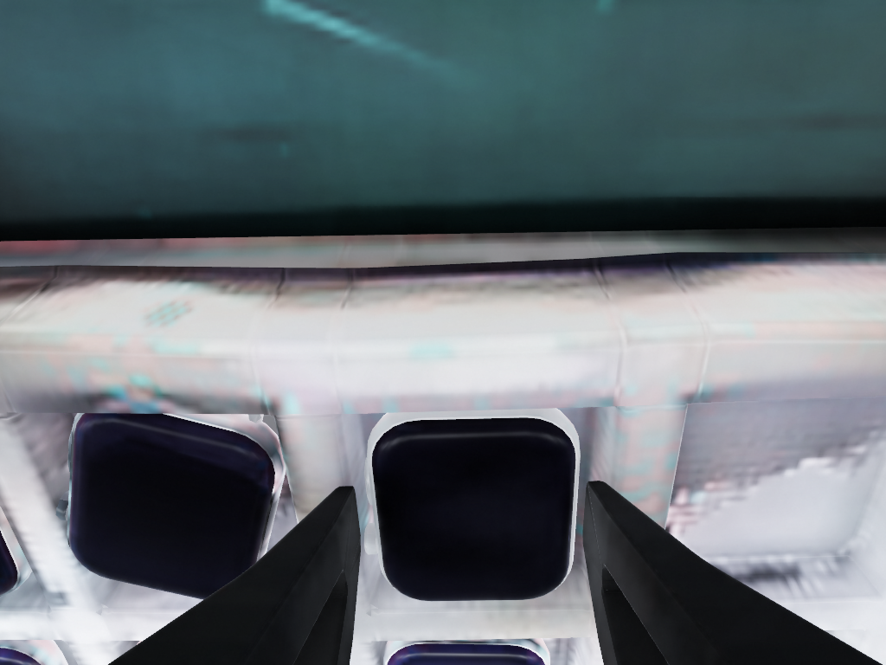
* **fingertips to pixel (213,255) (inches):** 3
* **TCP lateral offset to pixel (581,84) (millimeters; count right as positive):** +24
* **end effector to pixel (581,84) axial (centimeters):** 5
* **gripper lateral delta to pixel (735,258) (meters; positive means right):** +0.05
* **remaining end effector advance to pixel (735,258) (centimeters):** 2
